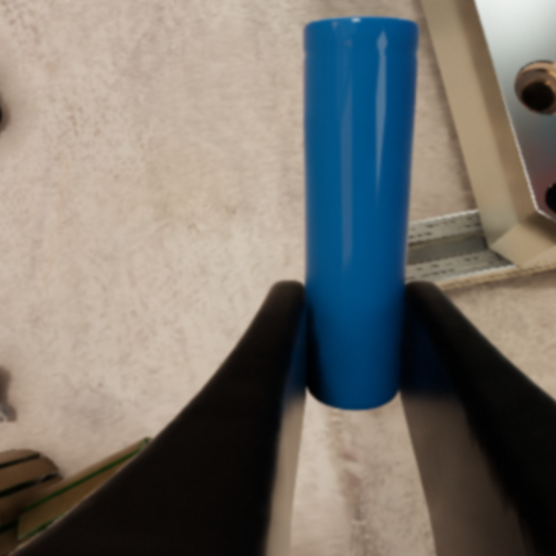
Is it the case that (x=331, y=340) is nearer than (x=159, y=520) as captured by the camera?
No

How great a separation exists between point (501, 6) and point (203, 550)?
18.1 centimetres

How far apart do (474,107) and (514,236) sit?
0.047 metres

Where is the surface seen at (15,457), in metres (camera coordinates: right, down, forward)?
(-0.096, 0.066, 0.195)

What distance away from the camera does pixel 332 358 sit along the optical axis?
0.088 m

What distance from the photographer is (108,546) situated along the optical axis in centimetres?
4.0

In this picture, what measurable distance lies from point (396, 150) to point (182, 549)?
0.061 meters

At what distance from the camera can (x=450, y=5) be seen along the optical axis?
0.561ft

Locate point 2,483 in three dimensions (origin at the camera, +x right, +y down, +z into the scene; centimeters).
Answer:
(-9.0, 6.8, 17.5)

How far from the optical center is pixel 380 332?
0.282 feet

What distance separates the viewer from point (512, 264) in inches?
7.08

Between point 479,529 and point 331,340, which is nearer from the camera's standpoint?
point 479,529

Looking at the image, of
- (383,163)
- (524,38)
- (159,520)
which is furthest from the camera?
(524,38)

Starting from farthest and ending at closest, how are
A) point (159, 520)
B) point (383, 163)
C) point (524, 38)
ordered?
1. point (524, 38)
2. point (383, 163)
3. point (159, 520)

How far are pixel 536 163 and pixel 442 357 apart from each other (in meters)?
0.107

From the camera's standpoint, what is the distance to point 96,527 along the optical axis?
4.3cm

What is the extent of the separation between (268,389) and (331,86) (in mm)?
45

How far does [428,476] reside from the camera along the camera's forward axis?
0.079 meters

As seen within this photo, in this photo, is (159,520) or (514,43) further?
(514,43)

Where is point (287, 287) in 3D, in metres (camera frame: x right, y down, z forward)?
(0.002, 0.002, 0.090)

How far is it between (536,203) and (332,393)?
0.097 m

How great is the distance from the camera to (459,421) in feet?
0.204

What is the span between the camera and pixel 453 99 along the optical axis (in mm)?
185
